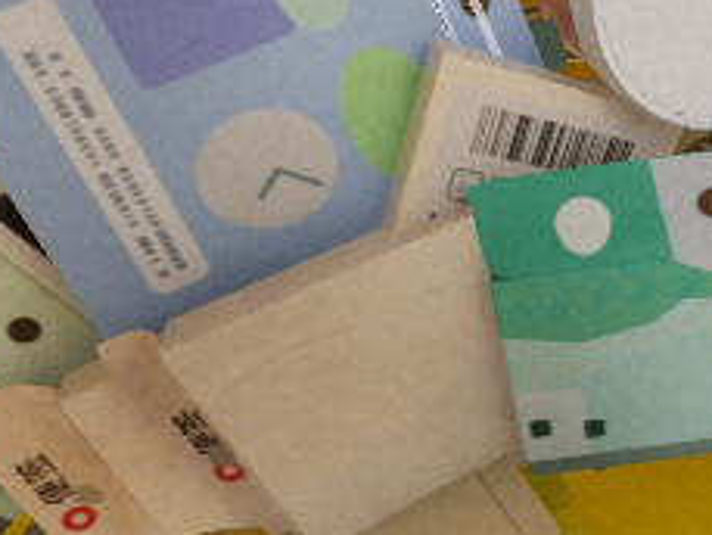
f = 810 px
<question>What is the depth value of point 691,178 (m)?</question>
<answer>0.147 m</answer>
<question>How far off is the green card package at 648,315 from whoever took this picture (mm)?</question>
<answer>158 mm</answer>
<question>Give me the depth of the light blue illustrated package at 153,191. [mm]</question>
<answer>182 mm</answer>
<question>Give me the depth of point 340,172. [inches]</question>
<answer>7.0 in</answer>
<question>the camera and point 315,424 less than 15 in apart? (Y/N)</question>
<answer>Y</answer>
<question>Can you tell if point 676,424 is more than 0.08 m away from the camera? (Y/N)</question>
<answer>Y</answer>
